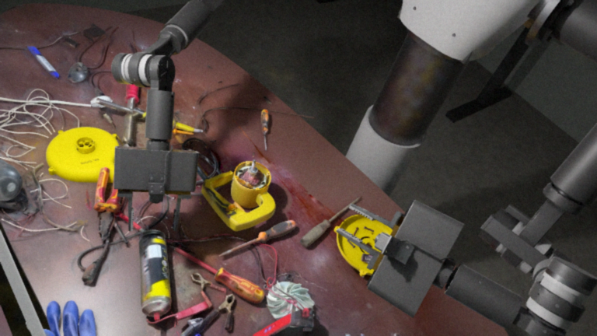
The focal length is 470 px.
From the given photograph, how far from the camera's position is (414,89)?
112.7 centimetres

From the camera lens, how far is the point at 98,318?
85.5cm

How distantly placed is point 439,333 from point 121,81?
0.82 meters

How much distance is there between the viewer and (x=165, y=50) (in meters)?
0.91

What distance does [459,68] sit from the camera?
1.08 m

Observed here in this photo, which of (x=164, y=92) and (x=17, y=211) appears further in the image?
(x=17, y=211)

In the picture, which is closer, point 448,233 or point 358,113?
point 448,233

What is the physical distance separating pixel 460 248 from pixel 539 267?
1.48 m

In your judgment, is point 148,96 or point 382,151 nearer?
point 148,96

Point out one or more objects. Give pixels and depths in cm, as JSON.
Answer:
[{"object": "black yellow spray can", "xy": [152, 298], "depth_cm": 84.5}, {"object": "yellow fan cover", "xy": [82, 169], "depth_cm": 102.5}, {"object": "blue glove", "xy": [86, 327], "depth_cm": 81.6}, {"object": "grey handled screwdriver", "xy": [307, 242], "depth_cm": 105.0}]

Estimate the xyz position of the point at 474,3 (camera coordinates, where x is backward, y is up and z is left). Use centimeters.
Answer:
(-91.4, 31.8, -34.1)

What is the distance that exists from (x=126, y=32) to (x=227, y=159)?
562 mm

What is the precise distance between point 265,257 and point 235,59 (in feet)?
6.12

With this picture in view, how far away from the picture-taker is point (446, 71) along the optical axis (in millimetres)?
1080

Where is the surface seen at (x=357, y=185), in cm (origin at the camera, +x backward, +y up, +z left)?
(-123.5, -4.6, -15.6)

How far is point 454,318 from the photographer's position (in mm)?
1042

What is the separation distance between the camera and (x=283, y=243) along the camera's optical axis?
105.9 centimetres

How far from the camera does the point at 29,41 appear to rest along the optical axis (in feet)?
4.21
